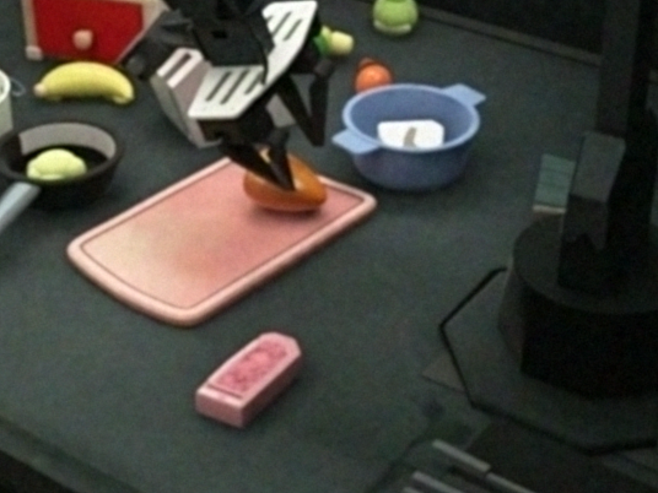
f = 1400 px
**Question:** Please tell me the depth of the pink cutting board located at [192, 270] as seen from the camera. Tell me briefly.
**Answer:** It's 106.7cm away.

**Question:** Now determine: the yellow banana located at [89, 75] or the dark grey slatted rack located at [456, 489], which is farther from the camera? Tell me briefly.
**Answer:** The yellow banana lies farther out.

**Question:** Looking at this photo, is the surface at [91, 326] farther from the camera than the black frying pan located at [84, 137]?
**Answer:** nope

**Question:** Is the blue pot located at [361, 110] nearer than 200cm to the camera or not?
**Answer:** yep

